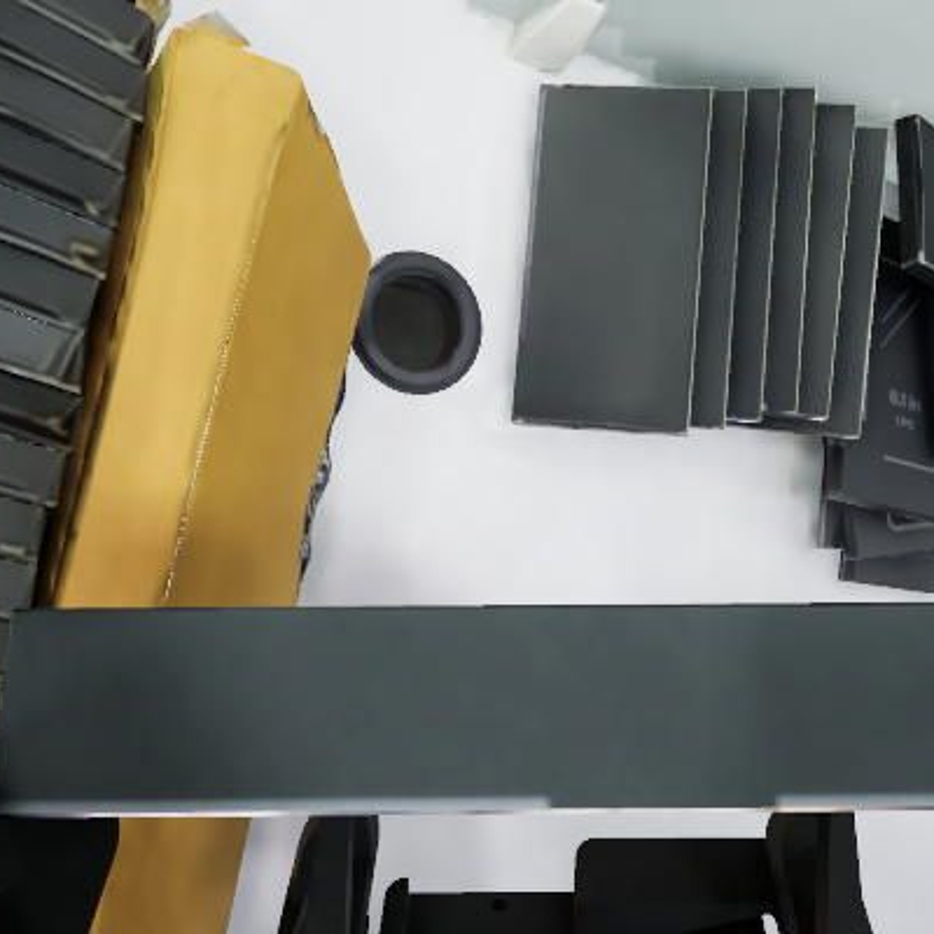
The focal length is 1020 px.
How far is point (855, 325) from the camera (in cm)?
58.9
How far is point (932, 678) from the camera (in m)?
0.072
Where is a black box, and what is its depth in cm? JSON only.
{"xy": [124, 718], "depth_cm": 7.1}
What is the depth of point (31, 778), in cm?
7.0
